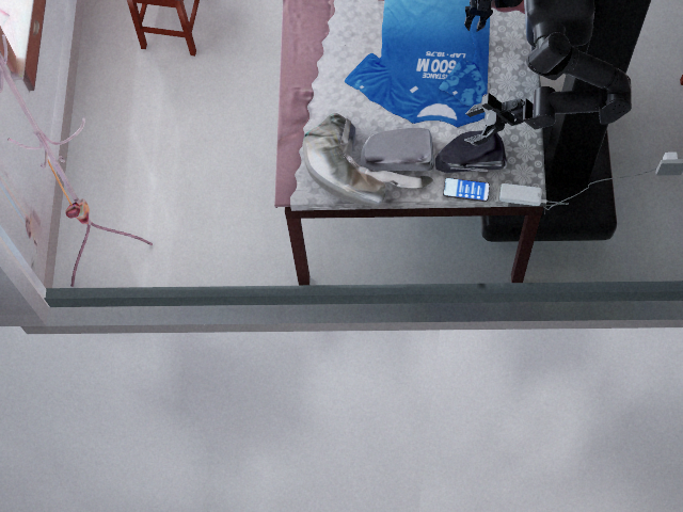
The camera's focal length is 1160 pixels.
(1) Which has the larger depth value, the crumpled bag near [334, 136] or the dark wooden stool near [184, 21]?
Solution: dark wooden stool
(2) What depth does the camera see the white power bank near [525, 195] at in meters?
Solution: 4.3
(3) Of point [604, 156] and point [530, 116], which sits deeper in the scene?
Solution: point [604, 156]
